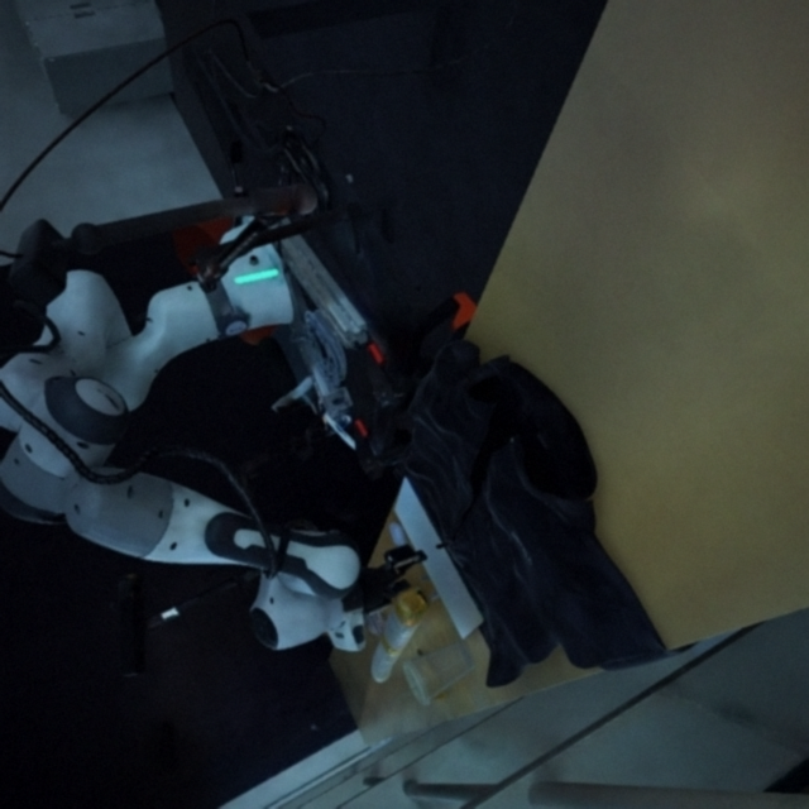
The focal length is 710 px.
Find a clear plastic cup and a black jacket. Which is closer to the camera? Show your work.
Clear plastic cup: at (445, 668), depth ≈ 141.1 cm
Black jacket: at (488, 513), depth ≈ 103.3 cm
Depths: 103.3 < 141.1
Closer to the camera: black jacket
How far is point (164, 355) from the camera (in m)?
1.240
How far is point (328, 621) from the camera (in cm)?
113.5
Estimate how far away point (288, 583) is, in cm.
109.2
